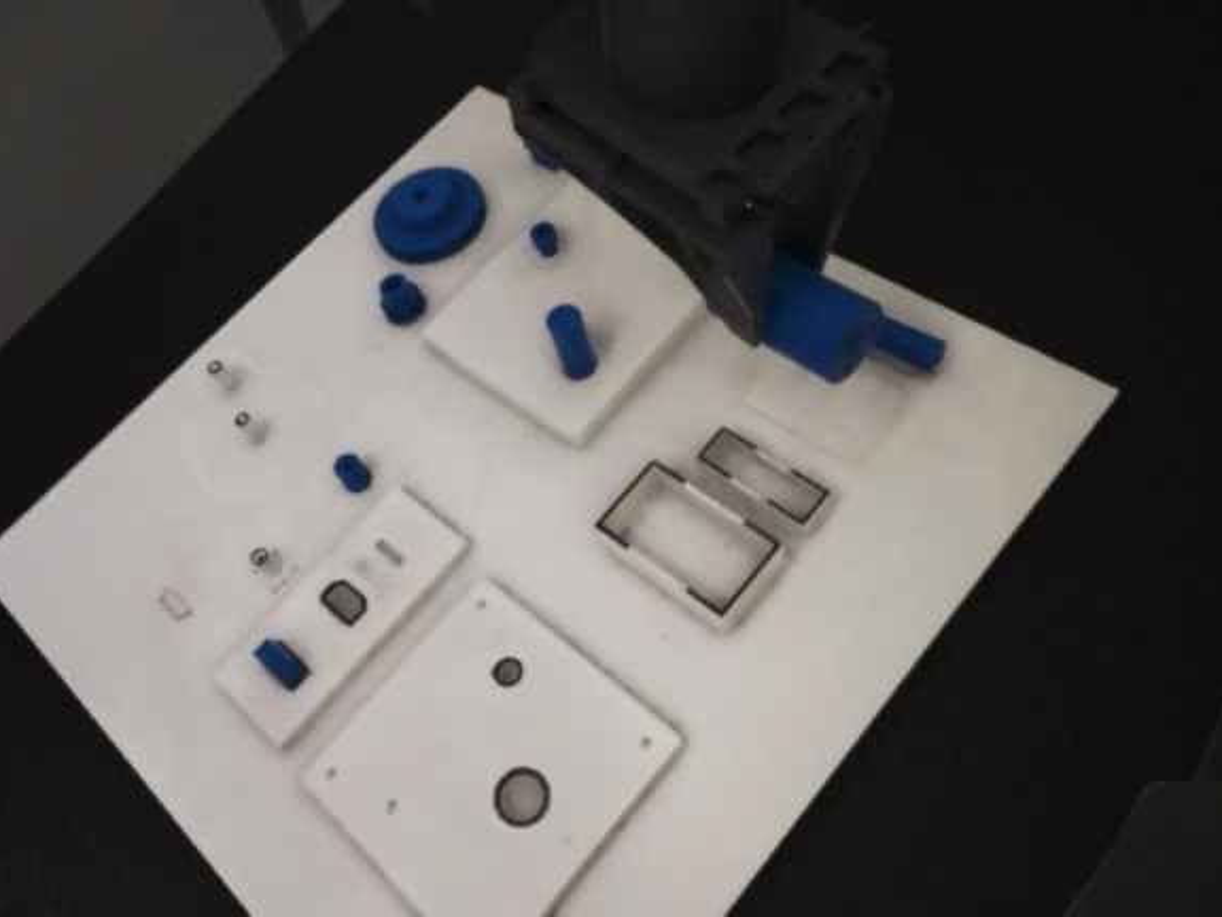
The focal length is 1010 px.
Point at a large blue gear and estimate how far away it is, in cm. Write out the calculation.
Position in the image: (427, 226)
Endpoints: (377, 236), (483, 194)
Apparent span = √((483 - 377)² + (236 - 194)²) = 114 px
True span ≈ 6.1 cm
Depth = focal length × true span / apparent span = 1010 × 6.1 / 114 = 54.0 cm
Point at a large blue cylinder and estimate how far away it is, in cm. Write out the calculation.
Position in the image: (826, 349)
Endpoints: (790, 360), (831, 280)
Apparent span = √((831 - 790)² + (360 - 280)²) = 90 px
True span ≈ 3.2 cm
Depth = focal length × true span / apparent span = 1010 × 3.2 / 90 = 35.9 cm
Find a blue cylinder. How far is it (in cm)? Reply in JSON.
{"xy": [919, 351], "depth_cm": 43.0}
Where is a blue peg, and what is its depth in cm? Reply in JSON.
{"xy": [575, 340], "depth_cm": 44.0}
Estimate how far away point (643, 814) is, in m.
0.38
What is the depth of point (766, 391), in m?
0.45
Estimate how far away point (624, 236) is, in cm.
49.9
